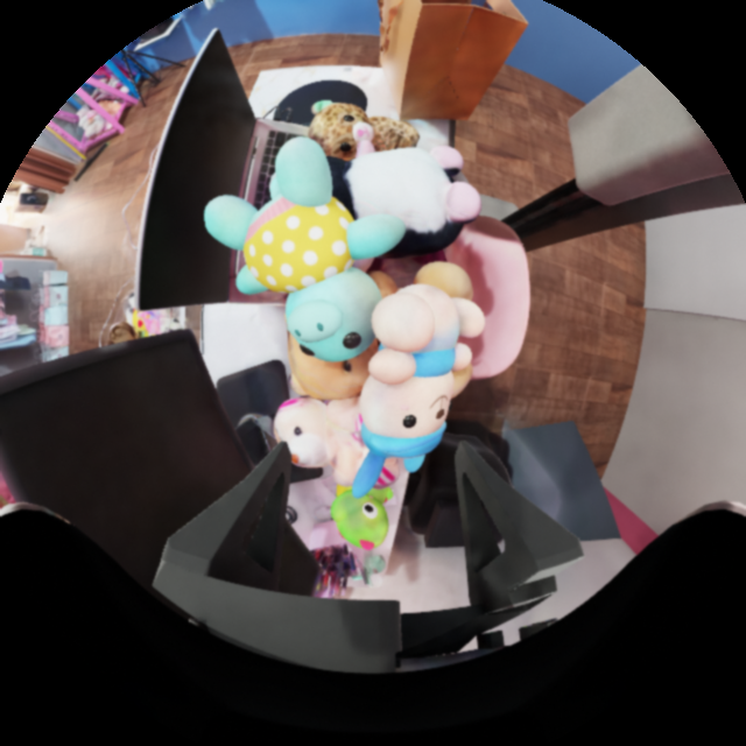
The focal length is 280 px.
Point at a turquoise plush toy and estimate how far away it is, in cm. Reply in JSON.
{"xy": [323, 232], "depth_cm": 19.4}
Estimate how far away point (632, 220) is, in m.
0.345
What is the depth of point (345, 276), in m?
0.218
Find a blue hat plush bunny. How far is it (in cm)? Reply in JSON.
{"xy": [398, 395], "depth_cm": 23.0}
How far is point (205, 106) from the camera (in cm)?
16.3
